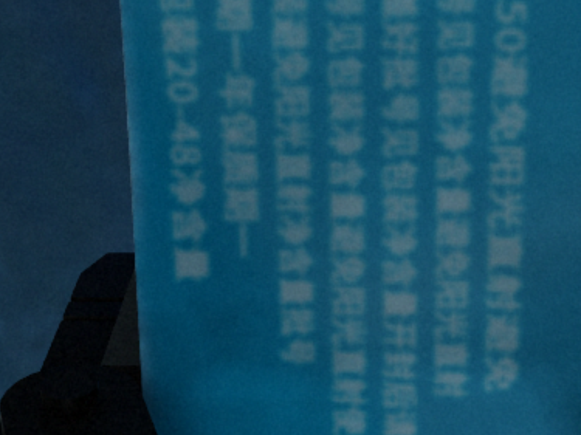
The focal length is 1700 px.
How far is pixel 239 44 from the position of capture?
0.446 ft

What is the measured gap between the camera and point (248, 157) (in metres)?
0.140

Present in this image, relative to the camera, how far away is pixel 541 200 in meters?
0.140

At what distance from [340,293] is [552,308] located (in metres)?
0.018

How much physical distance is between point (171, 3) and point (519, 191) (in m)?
0.032

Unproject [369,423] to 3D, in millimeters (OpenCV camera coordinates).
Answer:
(7, 18, 150)

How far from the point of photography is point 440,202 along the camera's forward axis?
5.54 inches

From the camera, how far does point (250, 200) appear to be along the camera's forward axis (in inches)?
5.58

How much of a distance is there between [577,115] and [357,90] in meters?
0.018

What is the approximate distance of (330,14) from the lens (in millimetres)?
135

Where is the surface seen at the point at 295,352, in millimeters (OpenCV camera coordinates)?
(0, 12, 148)

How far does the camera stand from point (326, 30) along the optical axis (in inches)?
5.32

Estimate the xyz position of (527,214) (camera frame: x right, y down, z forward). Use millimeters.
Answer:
(20, 0, 141)

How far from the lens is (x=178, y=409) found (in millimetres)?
151

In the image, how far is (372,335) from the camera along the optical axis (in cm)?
14.6
